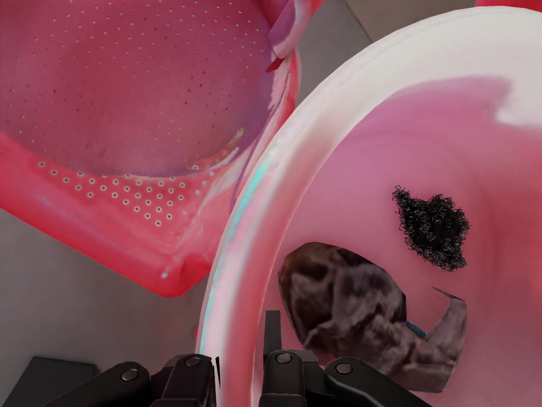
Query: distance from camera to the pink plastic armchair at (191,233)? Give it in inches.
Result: 17.7 inches
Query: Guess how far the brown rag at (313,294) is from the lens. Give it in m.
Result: 0.228 meters
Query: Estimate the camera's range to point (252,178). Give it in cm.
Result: 12.3 centimeters
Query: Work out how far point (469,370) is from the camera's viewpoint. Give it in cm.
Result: 30.7 centimeters
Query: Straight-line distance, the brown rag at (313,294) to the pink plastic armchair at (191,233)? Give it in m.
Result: 0.260 meters
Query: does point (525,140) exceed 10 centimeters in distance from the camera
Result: yes
